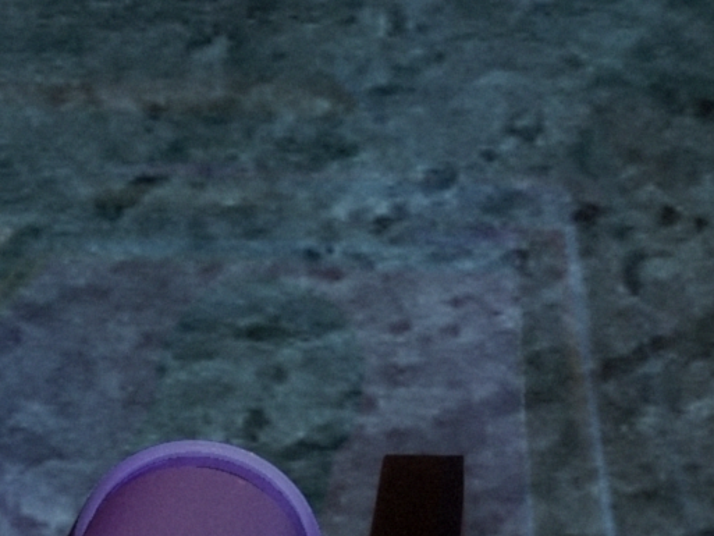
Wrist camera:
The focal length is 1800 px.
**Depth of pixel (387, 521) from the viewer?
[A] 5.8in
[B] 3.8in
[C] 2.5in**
A

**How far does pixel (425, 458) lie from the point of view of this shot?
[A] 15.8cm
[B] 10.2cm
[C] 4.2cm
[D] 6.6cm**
A

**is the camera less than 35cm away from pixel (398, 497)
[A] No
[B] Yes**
B

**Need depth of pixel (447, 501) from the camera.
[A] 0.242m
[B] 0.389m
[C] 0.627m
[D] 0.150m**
D

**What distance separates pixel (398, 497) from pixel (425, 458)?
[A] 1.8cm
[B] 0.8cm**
B

